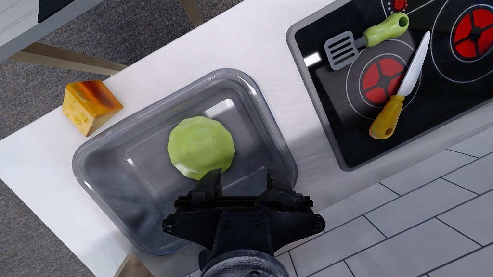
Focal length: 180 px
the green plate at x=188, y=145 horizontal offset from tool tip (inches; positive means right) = -3.4
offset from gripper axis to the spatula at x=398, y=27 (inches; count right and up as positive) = [+6.1, +5.8]
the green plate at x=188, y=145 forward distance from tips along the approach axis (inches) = 4.3
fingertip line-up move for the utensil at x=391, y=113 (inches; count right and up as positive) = [+6.5, +2.3]
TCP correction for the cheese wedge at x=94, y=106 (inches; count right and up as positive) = [-5.7, +2.7]
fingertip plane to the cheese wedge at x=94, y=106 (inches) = 0.7
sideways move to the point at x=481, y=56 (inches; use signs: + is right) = +11.0
